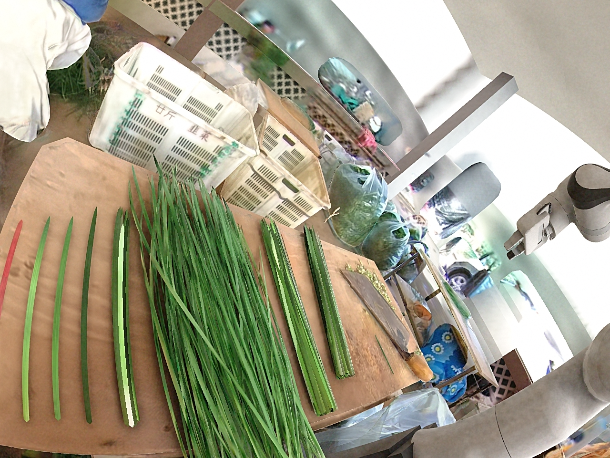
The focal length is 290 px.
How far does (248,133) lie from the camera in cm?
128.6

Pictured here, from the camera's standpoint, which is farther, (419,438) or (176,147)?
(176,147)

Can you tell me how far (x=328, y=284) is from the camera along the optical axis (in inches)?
19.52

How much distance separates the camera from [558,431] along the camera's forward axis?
213 millimetres

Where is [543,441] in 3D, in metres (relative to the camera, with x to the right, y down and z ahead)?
(0.314, 0.278, 0.220)

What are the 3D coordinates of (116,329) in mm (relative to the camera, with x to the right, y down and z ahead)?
(-161, 86, 205)

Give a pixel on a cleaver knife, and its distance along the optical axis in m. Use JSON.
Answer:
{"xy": [377, 306], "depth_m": 0.623}

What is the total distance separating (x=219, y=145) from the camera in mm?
1067

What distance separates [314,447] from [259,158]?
1.158m

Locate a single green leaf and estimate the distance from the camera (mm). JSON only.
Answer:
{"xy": [83, 344], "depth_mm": 176}

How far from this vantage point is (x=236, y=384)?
0.710 ft

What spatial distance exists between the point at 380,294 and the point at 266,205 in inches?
33.39

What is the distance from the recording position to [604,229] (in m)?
0.370

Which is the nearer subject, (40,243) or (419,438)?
(40,243)

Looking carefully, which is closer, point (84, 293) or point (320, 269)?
point (84, 293)

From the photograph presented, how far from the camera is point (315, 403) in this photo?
0.306 metres

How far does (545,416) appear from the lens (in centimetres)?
23.2

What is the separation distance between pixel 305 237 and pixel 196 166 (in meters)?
0.741

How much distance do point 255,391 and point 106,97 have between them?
107.4 centimetres
